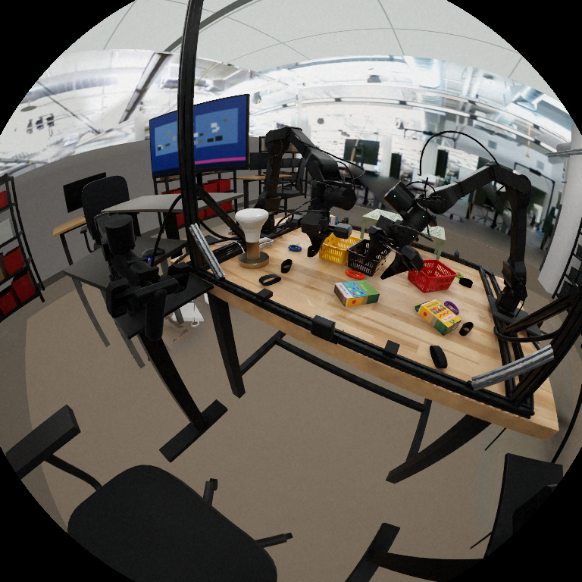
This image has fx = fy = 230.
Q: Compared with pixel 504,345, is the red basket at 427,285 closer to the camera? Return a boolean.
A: False
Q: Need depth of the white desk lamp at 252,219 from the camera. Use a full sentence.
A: In this image, the depth of the white desk lamp at 252,219 is roughly 59.9 cm.
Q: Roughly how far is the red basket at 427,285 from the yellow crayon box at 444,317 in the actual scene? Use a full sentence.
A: The 3D distance between the red basket at 427,285 and the yellow crayon box at 444,317 comes to 14.3 cm.
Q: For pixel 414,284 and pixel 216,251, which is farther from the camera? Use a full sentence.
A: As for pixel 414,284 and pixel 216,251, the farther away is pixel 216,251.
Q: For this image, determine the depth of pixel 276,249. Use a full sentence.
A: Relative to the camera, pixel 276,249 sits at a depth of 81.7 cm.
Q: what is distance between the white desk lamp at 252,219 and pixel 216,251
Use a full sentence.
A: A straight line from the white desk lamp at 252,219 to pixel 216,251 would be 22.1 cm long.
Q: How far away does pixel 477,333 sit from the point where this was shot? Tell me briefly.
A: The distance between the lens and pixel 477,333 is 44.5 cm.
